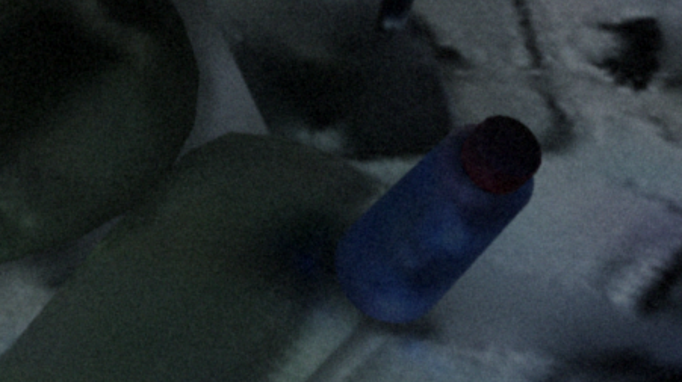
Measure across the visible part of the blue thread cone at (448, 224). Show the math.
Physical span ≈ 4.1 cm
Endpoints: (402, 178), (479, 255)
Span in pixels = √((479 - 402)² + (255 - 178)²) = 109 px
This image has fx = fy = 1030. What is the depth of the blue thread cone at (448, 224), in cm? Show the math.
Depth = focal length · physical span / span in pixels = 1030 · 4.1 / 109 = 38.7 cm
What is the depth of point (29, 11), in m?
0.44
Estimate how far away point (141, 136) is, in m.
0.43
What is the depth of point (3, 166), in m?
0.41
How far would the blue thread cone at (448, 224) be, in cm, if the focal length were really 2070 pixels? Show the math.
Depth = focal length · physical span / span in pixels = 2070 · 4.1 / 109 = 77.9 cm
